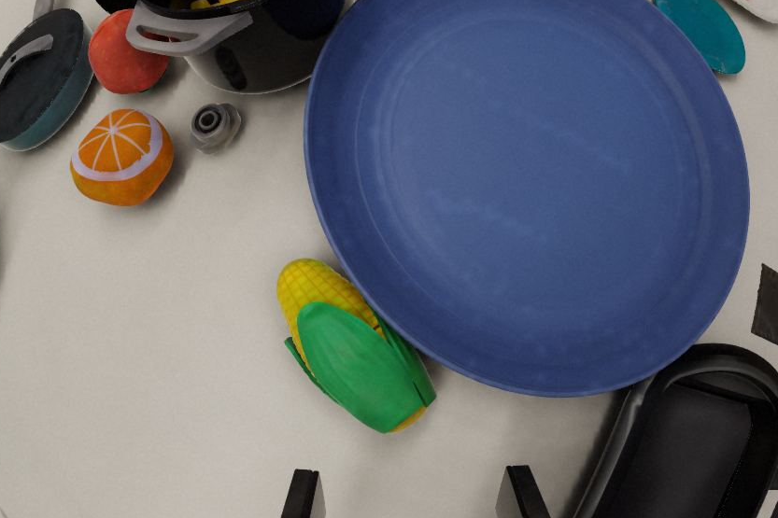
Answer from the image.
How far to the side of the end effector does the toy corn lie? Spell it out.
Left seventeen millimetres.

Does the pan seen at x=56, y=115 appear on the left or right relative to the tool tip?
Left.

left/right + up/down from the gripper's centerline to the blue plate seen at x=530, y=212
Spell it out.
Right sixty-three millimetres; up seventy-one millimetres.

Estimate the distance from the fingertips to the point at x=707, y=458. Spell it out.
Two hundred seven millimetres.

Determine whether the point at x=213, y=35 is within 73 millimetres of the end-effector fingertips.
No.

